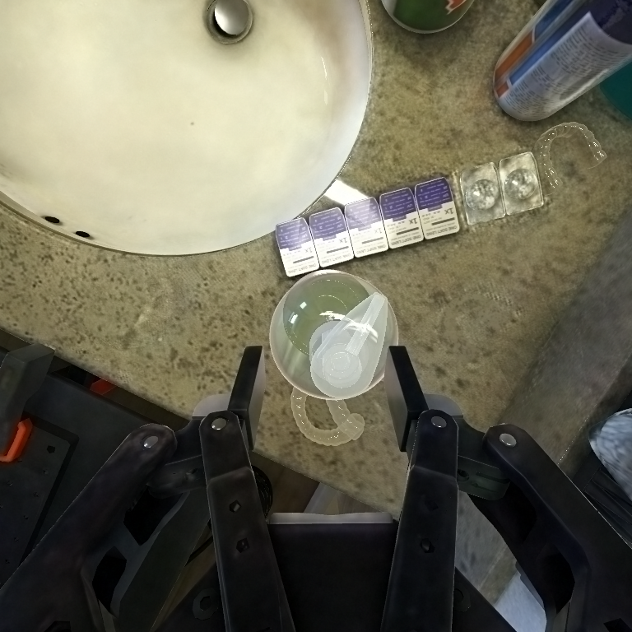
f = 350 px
[INFO] the dental retainer located at (568,131) forward distance from tips along the approach axis: 19.1 cm
[INFO] finger alignment to the blister strip located at (367,219): 3.8 cm to the right, 1.4 cm up
[INFO] TCP delta to the spot at (106,110): 24.8 cm to the left, 8.6 cm up, 35.1 cm forward
[INFO] tool-frame planar fingertip move to the dental retainer located at (568,131): 19.6 cm to the right, 7.6 cm up
